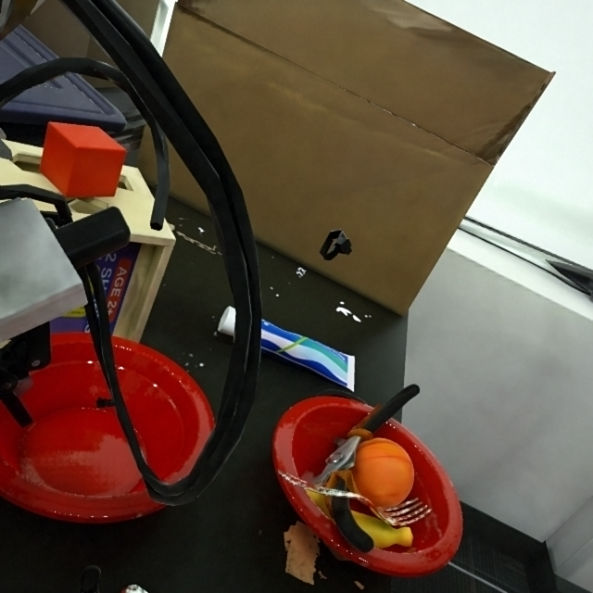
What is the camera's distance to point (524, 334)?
1.294m

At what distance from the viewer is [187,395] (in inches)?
16.97

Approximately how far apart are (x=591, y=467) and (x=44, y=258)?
1.589 meters

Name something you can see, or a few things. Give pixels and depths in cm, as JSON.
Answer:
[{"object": "silver utensil", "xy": [293, 479], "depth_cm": 34.3}, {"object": "blue white toothpaste tube", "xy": [313, 353], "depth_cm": 60.1}, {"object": "red block", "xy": [71, 172], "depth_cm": 41.8}]

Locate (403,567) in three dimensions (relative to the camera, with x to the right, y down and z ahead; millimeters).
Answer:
(77, 195, 375)

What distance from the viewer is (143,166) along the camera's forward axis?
0.855 meters

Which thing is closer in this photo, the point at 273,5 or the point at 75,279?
the point at 75,279

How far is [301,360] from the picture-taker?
0.598 meters

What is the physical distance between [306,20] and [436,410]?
107.3 centimetres

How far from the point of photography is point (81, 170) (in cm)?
42.3

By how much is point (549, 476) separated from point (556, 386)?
29.4 cm

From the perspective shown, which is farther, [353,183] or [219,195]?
[353,183]

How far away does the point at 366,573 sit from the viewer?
0.420 metres

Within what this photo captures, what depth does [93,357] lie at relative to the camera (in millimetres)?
437

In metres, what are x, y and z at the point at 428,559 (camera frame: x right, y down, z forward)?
(0.099, 0.197, 0.390)

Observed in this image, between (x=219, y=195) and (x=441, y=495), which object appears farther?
(x=441, y=495)

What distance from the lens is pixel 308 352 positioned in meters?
0.598

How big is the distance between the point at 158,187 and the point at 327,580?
0.338 m
